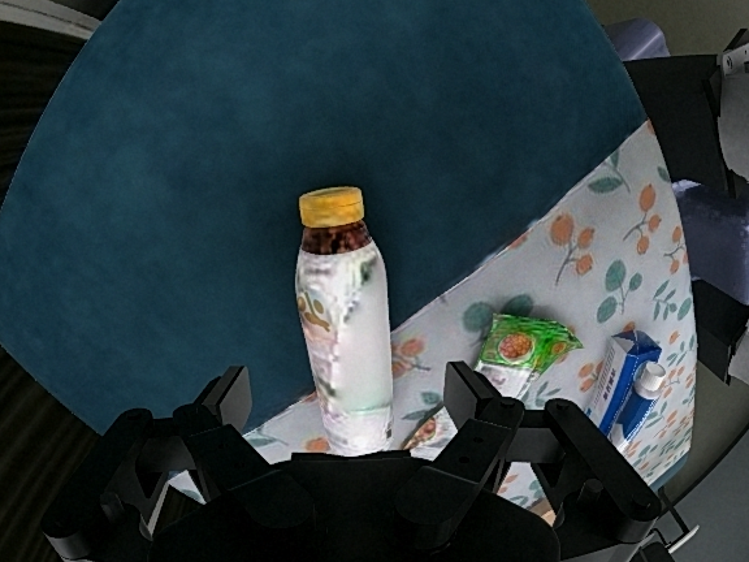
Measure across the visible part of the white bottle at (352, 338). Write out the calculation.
Actual size ≈ 5.7 cm
Edge pixels: (307, 343), (389, 334)
Size in the image = sqrt((389 - 307)^2 + (343 - 334)^2) = 82 px
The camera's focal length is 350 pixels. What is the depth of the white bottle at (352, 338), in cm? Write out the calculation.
Depth = focal length * actual size / size in the image = 350 * 5.7 / 82 = 24.3 cm
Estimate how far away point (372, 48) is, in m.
0.197
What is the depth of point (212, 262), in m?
0.255
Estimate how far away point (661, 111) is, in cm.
27.9
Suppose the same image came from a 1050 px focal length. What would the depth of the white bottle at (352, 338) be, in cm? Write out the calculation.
Depth = focal length * actual size / size in the image = 1050 * 5.7 / 82 = 73.0 cm
